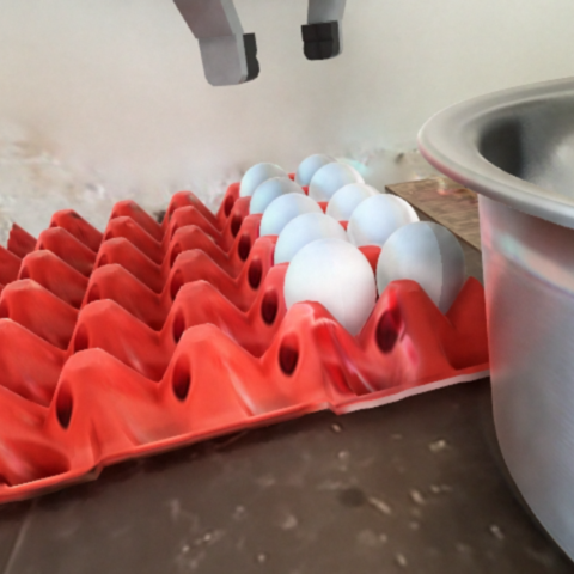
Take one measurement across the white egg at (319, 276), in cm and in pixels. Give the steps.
Real size ≈ 4.3 cm
Opposite edges: (289, 265), (375, 298)
Apparent size = sqrt((375 - 289)^2 + (298 - 265)^2) = 92 px
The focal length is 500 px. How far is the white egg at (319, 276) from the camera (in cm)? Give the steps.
Depth = focal length * real size / apparent size = 500 * 4.3 / 92 = 23.4 cm
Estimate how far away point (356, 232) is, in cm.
28.0
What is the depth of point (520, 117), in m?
0.201
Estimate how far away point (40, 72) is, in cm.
41.7
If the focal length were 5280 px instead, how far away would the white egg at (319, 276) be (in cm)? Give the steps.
Depth = focal length * real size / apparent size = 5280 * 4.3 / 92 = 246.8 cm
